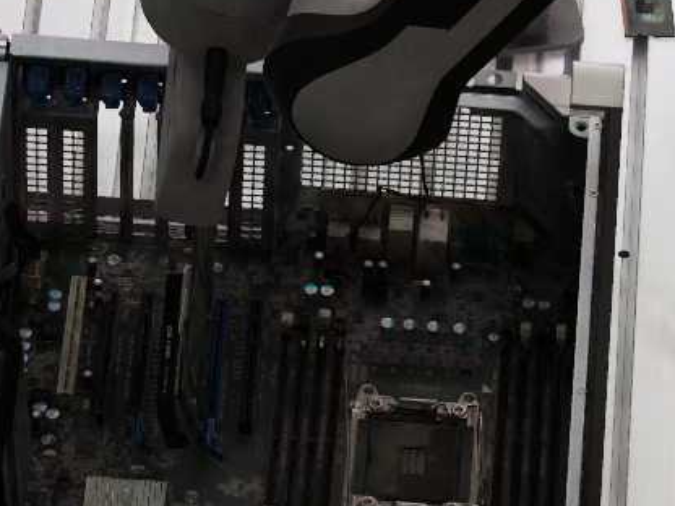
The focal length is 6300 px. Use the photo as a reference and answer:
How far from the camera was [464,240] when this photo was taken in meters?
3.586

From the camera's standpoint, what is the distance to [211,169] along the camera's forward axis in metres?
3.309

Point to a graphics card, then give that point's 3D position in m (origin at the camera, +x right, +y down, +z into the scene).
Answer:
(189, 310), at (-0.080, 0.031, 3.412)

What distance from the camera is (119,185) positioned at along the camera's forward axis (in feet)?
11.985

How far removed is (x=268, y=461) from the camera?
3496 mm

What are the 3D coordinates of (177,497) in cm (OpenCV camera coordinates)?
(-8.8, 13.5, 347.9)

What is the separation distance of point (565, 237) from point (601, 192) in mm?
119

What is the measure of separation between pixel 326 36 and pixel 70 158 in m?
0.525

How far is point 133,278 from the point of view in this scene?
3.577m

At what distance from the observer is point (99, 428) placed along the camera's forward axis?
11.507 feet

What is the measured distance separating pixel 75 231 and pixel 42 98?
0.109 metres

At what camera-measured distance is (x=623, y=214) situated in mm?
3651

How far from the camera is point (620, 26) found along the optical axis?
3744 mm

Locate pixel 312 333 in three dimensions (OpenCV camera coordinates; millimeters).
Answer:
(-14, 45, 3555)

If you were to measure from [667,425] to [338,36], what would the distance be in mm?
481
